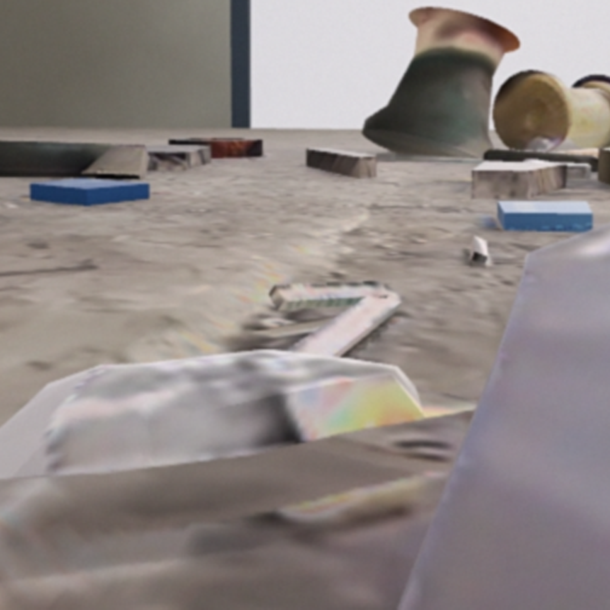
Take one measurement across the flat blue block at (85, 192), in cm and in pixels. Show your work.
Real span: about 7.9 cm
Edge pixels: (30, 192), (149, 192)
Span in the image = 149 - 30 = 119 px
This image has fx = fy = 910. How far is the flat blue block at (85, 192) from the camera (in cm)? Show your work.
Distance from the camera = focal length * real span / span in the image = 910 * 7.9 / 119 = 60.4 cm
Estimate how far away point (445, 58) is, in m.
1.235
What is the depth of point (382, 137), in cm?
126.9
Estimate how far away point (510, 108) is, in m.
1.319
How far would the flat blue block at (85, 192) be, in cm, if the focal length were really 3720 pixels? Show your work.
Distance from the camera = focal length * real span / span in the image = 3720 * 7.9 / 119 = 247.0 cm
